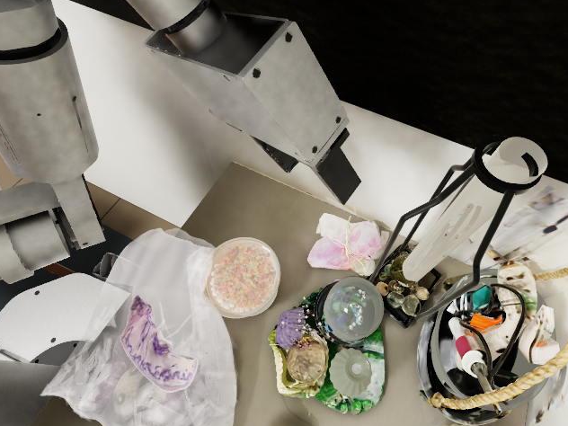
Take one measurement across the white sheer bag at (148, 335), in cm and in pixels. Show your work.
Physical size ≈ 21.4 cm
Edges: (96, 306), (237, 385)
Size in the image = √((237 - 96)² + (385 - 306)²) = 162 px
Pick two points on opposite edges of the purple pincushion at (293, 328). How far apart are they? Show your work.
Physical size ≈ 3.9 cm
Edges: (277, 323), (304, 332)
Size in the image = √((304 - 277)² + (332 - 323)²) = 28 px
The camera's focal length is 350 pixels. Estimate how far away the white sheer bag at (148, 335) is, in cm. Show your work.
Depth = focal length · physical size / size in the image = 350 · 21.4 / 162 = 46.2 cm
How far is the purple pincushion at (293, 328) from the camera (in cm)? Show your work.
Depth = focal length · physical size / size in the image = 350 · 3.9 / 28 = 48.8 cm
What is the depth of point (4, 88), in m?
0.170
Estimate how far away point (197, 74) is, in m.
0.223
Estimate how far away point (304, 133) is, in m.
0.217
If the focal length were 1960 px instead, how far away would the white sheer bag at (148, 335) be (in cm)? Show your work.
Depth = focal length · physical size / size in the image = 1960 · 21.4 / 162 = 258.9 cm
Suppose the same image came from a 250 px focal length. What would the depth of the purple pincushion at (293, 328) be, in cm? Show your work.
Depth = focal length · physical size / size in the image = 250 · 3.9 / 28 = 34.8 cm
